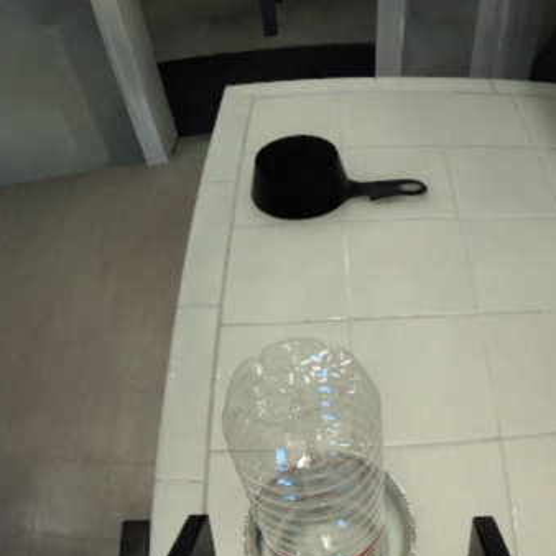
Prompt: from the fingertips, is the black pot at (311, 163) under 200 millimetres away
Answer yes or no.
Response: No

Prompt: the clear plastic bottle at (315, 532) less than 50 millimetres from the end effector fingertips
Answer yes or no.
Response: Yes

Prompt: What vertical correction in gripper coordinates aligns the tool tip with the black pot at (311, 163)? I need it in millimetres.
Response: Up: 145 millimetres

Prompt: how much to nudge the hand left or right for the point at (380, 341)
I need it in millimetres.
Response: Right: 26 millimetres

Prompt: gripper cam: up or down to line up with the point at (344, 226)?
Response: Up

